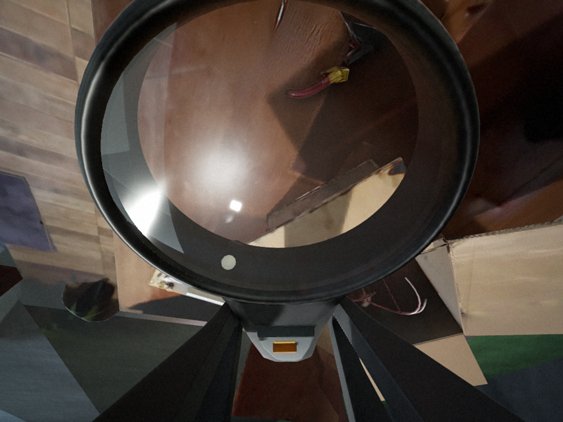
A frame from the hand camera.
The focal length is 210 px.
**Please tell me the depth of the black handheld magnifier at (x=309, y=198) as seen from the camera.**
About 4.2 centimetres

**Which object, the point at (x=463, y=367) or the point at (x=189, y=341), has more distance to the camera?**
The point at (x=463, y=367)

**checking depth order, the point at (x=368, y=383) or the point at (x=518, y=269) nearer the camera?**
The point at (x=368, y=383)

**Depth to the point at (x=498, y=282), please.**
About 21.9 centimetres

